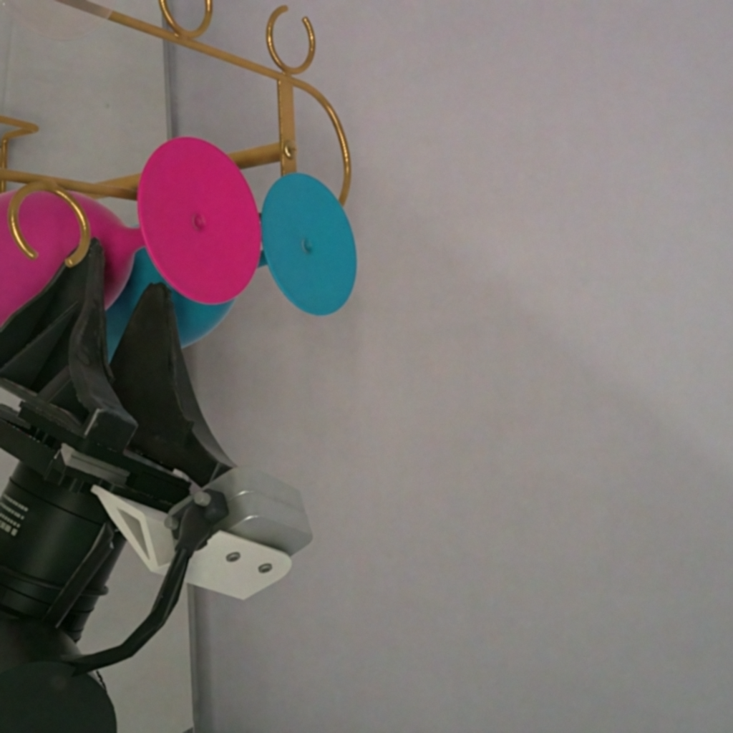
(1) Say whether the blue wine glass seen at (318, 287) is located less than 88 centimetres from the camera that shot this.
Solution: yes
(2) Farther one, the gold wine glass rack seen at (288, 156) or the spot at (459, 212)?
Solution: the spot at (459, 212)
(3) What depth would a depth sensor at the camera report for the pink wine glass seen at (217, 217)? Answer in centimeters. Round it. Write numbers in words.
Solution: forty-three centimetres
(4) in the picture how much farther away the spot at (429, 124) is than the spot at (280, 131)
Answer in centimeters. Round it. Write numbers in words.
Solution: twenty-seven centimetres
